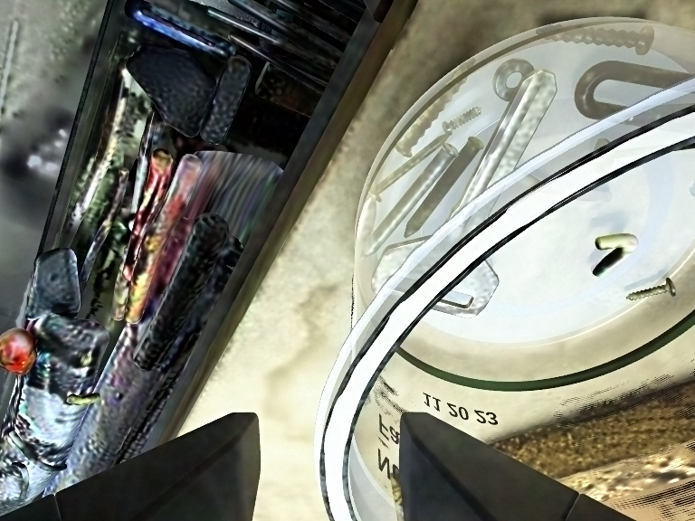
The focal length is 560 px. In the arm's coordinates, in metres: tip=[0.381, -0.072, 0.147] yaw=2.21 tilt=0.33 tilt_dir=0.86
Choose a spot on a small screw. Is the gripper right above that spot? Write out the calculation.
Small screw: pixel (645, 293)
Going straight down, the gripper lands at: (317, 228)
Offset right in the image ≈ 0.087 m
Offset up in the image ≈ -0.022 m
Image right, in the arm's axes = (cos(yaw), sin(yaw)) = (cos(2.21), sin(2.21)) = (-0.597, 0.803)
Image up, in the arm's axes = (-sin(yaw), cos(yaw)) = (-0.803, -0.597)
Move = offset right × image right + offset up × image up = 0.087 × (-0.597, 0.803) + (-0.022) × (-0.803, -0.597) = (-0.034, 0.083) m
Goal = tip + move = (0.381, -0.072) + (-0.034, 0.083) = (0.347, 0.011) m
Length of the move = √((-0.034)² + 0.083²) = 0.090 m
Lined up (within 0.02 m)? 0.090 ≥ 0.02, so no
